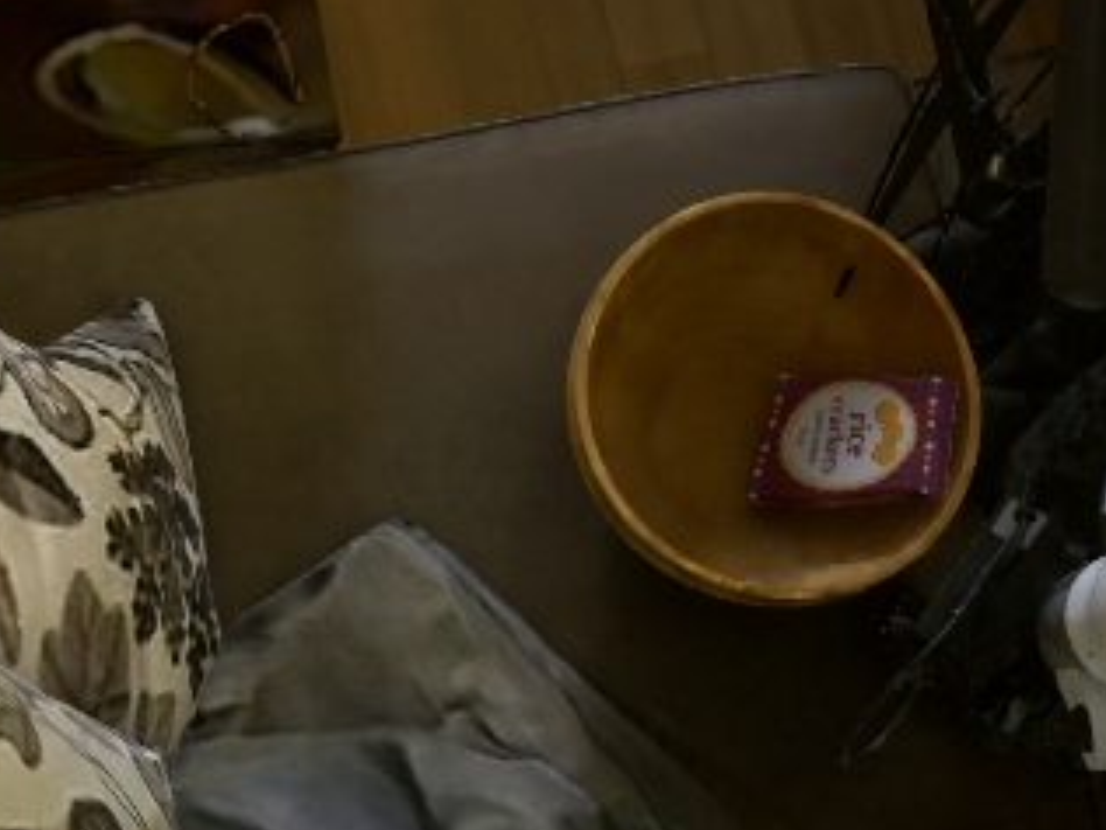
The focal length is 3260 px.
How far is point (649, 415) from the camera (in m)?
2.267
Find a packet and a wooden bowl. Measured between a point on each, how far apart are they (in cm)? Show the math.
Packet: at (799, 464), depth ≈ 222.5 cm
Wooden bowl: at (726, 309), depth ≈ 227.6 cm
Gap across the image ≈ 11.4 cm
Depth gap = 227.6 - 222.5 = 5.1 cm
Straight-line distance = √(gap across the image² + depth gap²) = √(11.4² + 5.1²) = 12.5 cm
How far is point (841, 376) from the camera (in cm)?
222.4
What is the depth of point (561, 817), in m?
2.119
